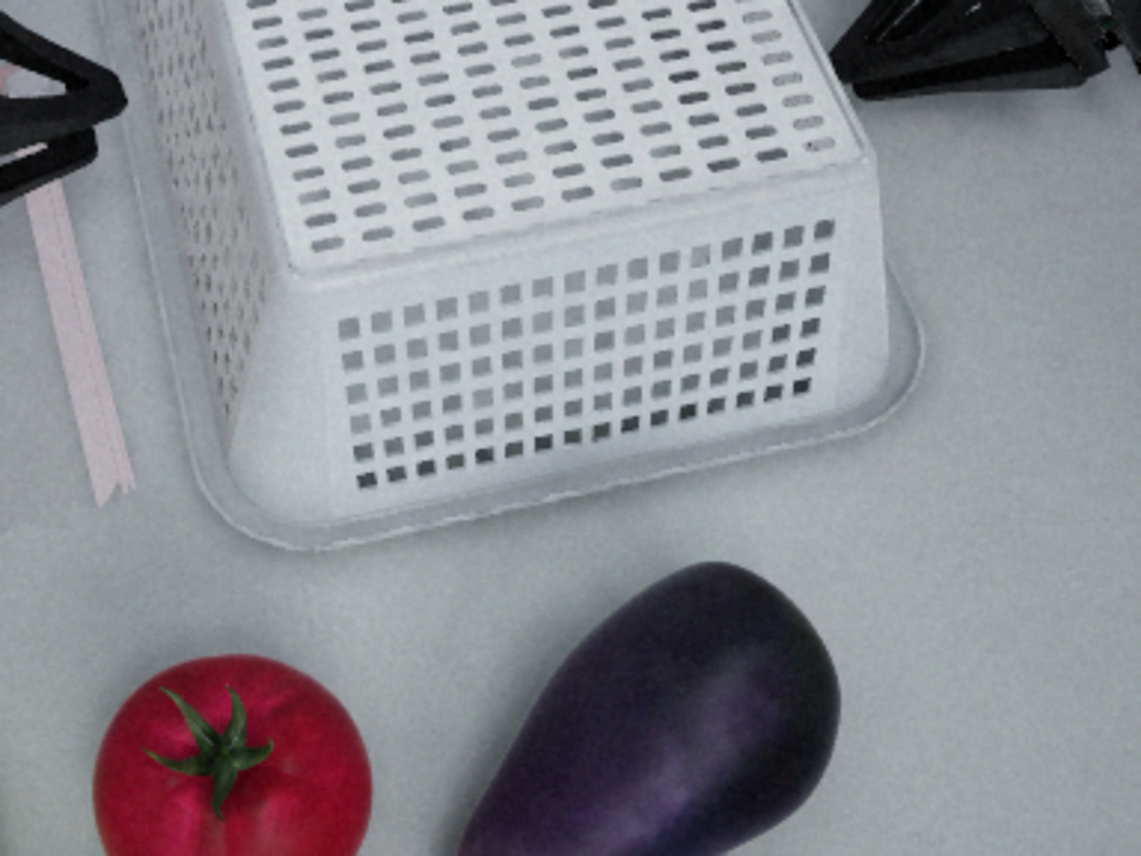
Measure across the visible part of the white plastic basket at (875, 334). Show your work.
True size ≈ 26.2 cm
Edges: (154, 287), (870, 142)
Size in pixels = sqrt((870 - 154)^2 + (287 - 142)^2) = 731 px
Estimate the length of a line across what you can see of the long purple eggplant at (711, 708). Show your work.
True size ≈ 8.8 cm
Edges: (528, 708), (840, 708)
Size in pixels = 840 - 528 = 312 px
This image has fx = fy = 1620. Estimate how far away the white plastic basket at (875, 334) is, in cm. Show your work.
Distance = focal length * true size / size in pixels = 1620 * 26.2 / 731 = 58.1 cm
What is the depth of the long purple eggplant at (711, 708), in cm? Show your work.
Distance = focal length * true size / size in pixels = 1620 * 8.8 / 312 = 45.7 cm
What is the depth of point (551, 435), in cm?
57.7
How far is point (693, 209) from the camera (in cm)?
49.8
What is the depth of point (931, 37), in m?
0.585
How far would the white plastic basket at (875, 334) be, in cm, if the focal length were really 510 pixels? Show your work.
Distance = focal length * true size / size in pixels = 510 * 26.2 / 731 = 18.3 cm
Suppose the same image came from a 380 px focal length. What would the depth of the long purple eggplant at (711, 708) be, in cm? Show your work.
Distance = focal length * true size / size in pixels = 380 * 8.8 / 312 = 10.7 cm
